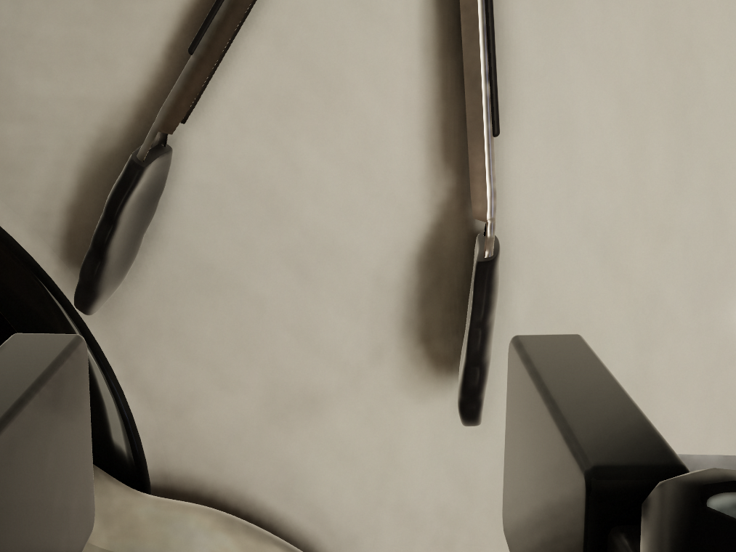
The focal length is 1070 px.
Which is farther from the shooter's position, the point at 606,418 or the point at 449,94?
the point at 449,94

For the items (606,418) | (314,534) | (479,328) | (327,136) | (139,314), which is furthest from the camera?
(314,534)

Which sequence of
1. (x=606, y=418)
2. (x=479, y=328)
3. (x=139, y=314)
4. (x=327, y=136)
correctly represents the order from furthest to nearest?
(x=139, y=314)
(x=327, y=136)
(x=479, y=328)
(x=606, y=418)

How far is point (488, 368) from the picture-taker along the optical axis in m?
0.27

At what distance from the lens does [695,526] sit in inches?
2.32

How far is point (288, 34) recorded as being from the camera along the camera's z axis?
275mm

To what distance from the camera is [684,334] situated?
0.954 ft

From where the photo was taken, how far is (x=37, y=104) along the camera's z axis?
0.964 feet

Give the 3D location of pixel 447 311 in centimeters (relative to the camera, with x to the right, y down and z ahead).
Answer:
(2.2, 1.0, 29.9)

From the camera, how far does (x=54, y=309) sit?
1.027ft

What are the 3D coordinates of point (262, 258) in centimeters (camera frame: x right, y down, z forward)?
(-3.0, -0.5, 30.1)

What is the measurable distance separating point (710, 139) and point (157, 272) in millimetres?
154

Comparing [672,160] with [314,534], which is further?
[314,534]

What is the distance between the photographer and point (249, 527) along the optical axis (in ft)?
1.04

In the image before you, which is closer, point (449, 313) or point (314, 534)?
point (449, 313)

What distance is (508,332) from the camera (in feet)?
0.98

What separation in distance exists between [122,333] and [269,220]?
6.0cm

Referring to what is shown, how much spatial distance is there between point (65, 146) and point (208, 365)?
76mm

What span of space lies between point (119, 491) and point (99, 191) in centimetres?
8.9

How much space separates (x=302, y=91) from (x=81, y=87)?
0.06 meters

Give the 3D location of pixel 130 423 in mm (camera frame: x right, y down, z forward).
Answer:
(-73, 45, 327)

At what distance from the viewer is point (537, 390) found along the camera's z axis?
90 mm

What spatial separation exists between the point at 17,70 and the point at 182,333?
0.09m
